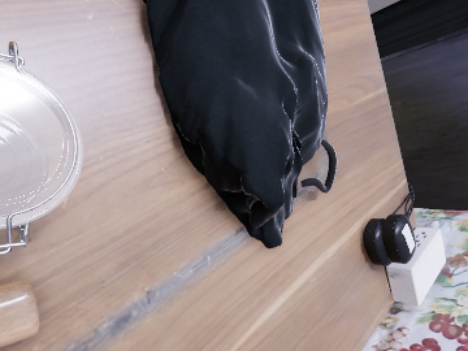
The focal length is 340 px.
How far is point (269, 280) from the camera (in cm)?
38.0
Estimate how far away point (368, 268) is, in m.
0.524
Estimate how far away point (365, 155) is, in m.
0.529
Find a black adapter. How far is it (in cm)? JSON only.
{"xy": [397, 251], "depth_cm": 48.5}
